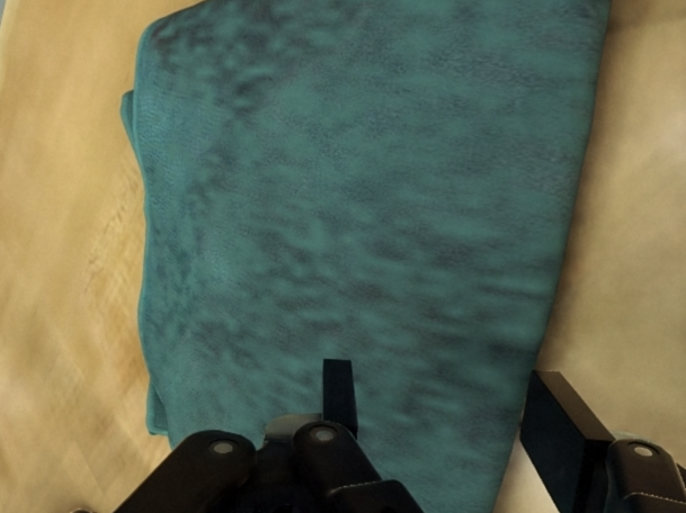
shift to point the fingers at the point at column 110, row 182 (centimetres): left: 14.2 and up: 3.5
the point at column 534, row 486 side-to-side offset from the jaws (centimetres): right: 3.8
remaining end effector advance to the point at column 534, row 486 (centimetres): 2.0
the point at column 110, row 182 along-axis distance ahead of gripper (centimetres): 18.2
